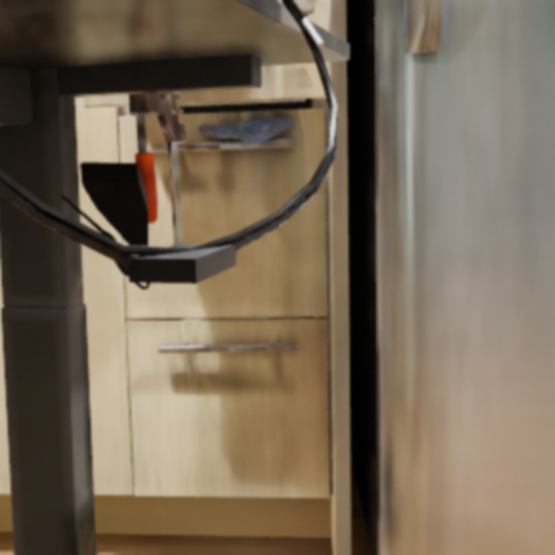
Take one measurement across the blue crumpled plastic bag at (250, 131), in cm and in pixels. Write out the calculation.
Real size: about 11.6 cm
Opposite edges: (208, 136), (289, 127)
Size in pixels = sqrt((289 - 208)^2 + (136 - 127)^2) = 81 px
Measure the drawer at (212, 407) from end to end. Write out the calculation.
Real size: about 29.8 cm
Opposite edges: (131, 407), (328, 407)
Size in pixels = 328 - 131 = 197 px
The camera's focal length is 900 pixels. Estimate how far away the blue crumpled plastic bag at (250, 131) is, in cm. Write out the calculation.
Depth = focal length * real size / size in pixels = 900 * 11.6 / 81 = 128.9 cm
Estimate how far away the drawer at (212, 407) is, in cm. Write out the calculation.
Depth = focal length * real size / size in pixels = 900 * 29.8 / 197 = 136.1 cm
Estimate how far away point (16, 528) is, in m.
0.974
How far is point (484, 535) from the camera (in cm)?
116.6
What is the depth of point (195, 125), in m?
1.318
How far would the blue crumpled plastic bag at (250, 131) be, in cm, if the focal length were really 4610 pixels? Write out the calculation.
Depth = focal length * real size / size in pixels = 4610 * 11.6 / 81 = 660.2 cm
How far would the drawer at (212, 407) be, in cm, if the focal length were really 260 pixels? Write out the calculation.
Depth = focal length * real size / size in pixels = 260 * 29.8 / 197 = 39.3 cm
